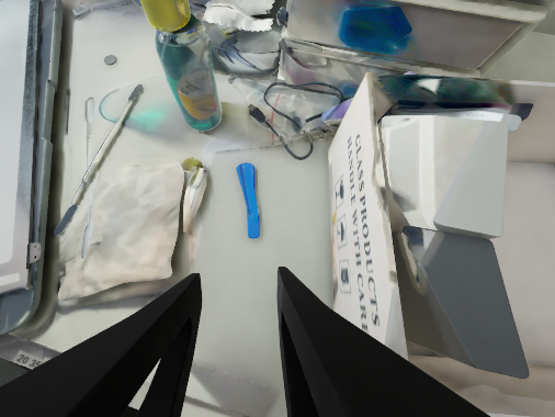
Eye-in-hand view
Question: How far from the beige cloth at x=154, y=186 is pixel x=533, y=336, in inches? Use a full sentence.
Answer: The distance from pixel x=533, y=336 to the beige cloth at x=154, y=186 is 12.7 inches.

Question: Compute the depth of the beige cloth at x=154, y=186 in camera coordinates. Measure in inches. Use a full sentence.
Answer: The distance from the camera to the beige cloth at x=154, y=186 is 8.4 inches.

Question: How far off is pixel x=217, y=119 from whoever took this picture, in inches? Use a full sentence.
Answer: The distance from the camera to pixel x=217, y=119 comes out to 9.2 inches.

